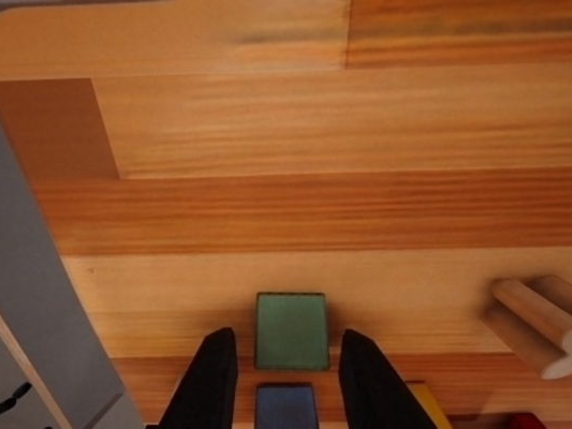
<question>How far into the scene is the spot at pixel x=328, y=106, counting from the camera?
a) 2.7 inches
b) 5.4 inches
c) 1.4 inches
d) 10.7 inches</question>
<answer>a</answer>
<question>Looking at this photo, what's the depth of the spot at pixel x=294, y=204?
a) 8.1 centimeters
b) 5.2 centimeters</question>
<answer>a</answer>
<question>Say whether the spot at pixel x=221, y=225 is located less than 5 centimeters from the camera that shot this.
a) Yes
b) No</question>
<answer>b</answer>
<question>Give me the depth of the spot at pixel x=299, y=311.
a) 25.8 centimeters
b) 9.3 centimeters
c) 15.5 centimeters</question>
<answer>b</answer>
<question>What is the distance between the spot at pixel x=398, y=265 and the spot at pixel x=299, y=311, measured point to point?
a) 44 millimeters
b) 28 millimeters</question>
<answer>a</answer>
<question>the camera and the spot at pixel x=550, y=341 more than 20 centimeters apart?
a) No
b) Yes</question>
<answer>a</answer>
